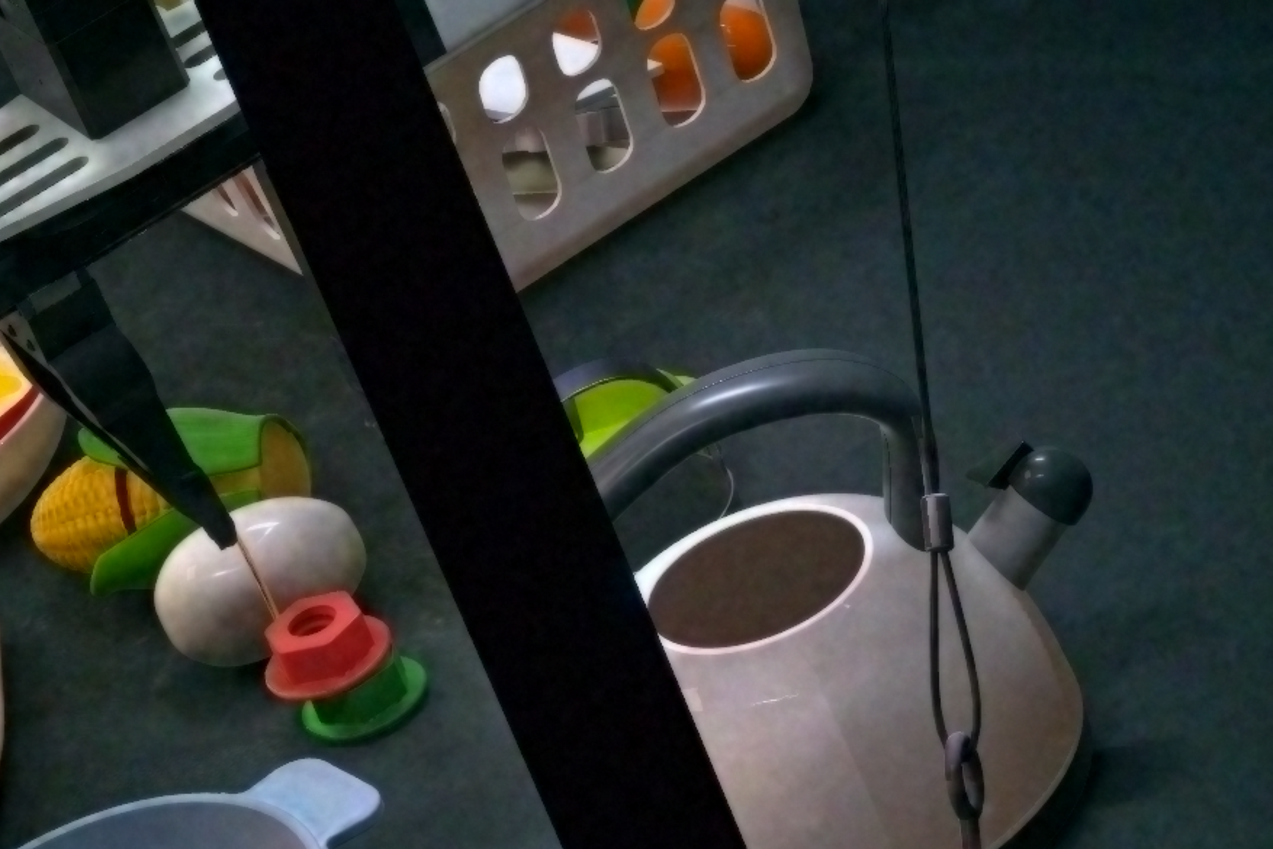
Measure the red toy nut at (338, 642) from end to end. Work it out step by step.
Real size ≈ 3.1 cm
Edges: (271, 657), (390, 632)
Size in the image = √((390 − 271)² + (657 − 632)²) = 122 px
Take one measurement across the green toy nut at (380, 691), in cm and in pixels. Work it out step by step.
Real size ≈ 3.4 cm
Edges: (315, 738), (419, 664)
Size in the image = √((419 − 315)² + (738 − 664)²) = 128 px
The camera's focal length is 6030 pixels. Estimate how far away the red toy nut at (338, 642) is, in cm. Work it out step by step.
Distance = focal length × real size ÷ size in the image = 6030 × 3.1 ÷ 122 = 153.2 cm
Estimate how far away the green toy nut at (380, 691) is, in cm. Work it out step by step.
Distance = focal length × real size ÷ size in the image = 6030 × 3.4 ÷ 128 = 160.2 cm
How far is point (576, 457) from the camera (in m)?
0.866
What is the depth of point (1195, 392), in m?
1.539
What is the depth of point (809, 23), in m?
1.779
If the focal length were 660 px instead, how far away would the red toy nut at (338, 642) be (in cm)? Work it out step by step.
Distance = focal length × real size ÷ size in the image = 660 × 3.1 ÷ 122 = 16.8 cm
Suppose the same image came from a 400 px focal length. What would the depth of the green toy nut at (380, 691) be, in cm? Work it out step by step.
Distance = focal length × real size ÷ size in the image = 400 × 3.4 ÷ 128 = 10.6 cm
